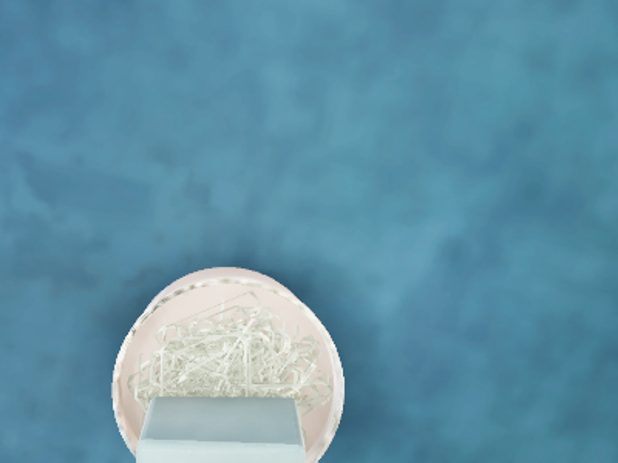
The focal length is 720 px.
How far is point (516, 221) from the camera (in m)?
0.215
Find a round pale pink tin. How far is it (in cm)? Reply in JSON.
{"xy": [272, 352], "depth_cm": 18.4}
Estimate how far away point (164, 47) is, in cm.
20.5
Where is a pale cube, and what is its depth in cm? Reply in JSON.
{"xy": [230, 459], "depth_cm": 15.2}
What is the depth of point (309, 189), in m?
0.213
